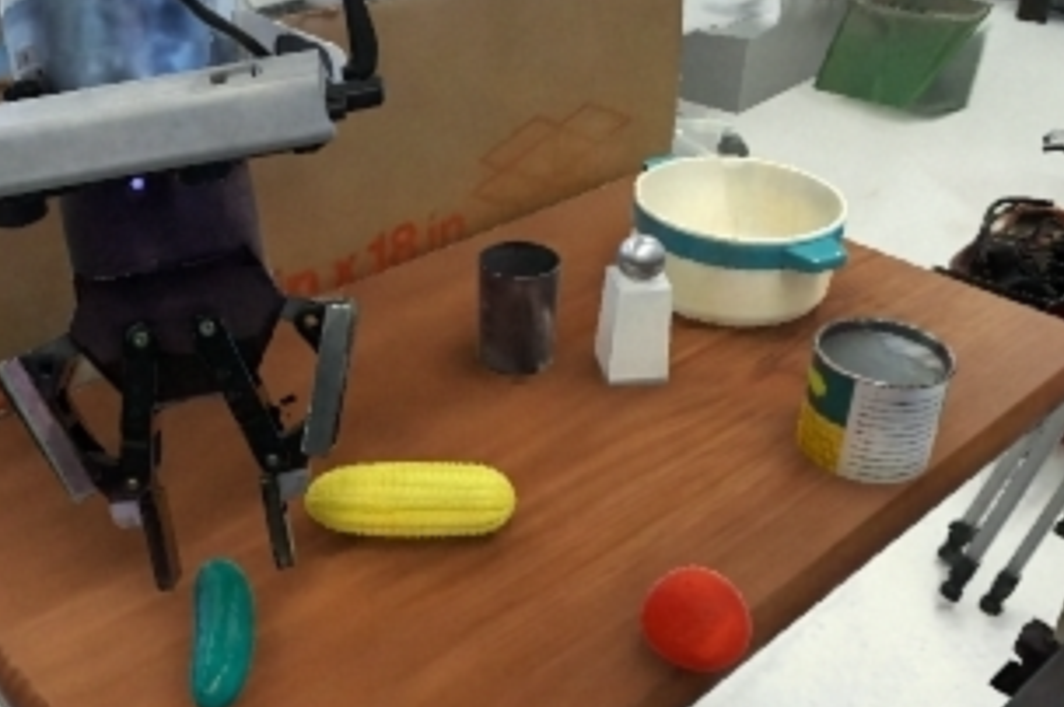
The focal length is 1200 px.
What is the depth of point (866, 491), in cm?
57.2
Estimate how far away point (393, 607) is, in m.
0.502
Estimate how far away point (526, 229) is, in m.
0.822
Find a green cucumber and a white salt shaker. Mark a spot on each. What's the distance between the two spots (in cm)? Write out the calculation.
Green cucumber: at (222, 621), depth ≈ 46.2 cm
White salt shaker: at (624, 344), depth ≈ 63.9 cm
Difference across the image ≈ 21.0 cm
Depth difference = 63.9 - 46.2 = 17.7 cm
Total distance = sqrt(difference across the image^2 + depth difference^2) = sqrt(21.0^2 + 17.7^2) = 27.5 cm
